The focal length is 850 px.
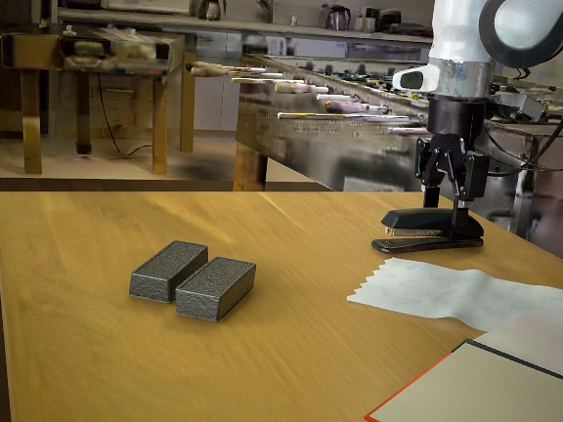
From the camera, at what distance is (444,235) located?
120.2 cm

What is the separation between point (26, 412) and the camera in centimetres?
67.5

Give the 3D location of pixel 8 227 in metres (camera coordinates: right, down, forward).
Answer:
(-0.362, 0.021, 1.123)

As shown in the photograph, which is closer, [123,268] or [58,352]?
[58,352]

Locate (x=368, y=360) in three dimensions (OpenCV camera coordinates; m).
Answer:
(0.084, 0.146, 0.823)

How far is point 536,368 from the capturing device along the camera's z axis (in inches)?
28.43

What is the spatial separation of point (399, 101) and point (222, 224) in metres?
1.142

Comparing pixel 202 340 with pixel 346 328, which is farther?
pixel 346 328

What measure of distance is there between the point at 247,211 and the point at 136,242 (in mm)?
241

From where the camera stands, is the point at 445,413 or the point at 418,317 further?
the point at 418,317

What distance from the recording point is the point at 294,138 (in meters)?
2.792

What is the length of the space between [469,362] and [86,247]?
53.7cm

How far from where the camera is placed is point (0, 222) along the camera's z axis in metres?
1.140

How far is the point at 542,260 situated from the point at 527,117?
0.684ft

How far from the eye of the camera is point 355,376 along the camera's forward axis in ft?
2.586

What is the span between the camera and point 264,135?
2.999 m

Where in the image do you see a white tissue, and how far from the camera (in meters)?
[509, 303], 1.008 meters

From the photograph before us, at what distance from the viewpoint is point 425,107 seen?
7.032 feet
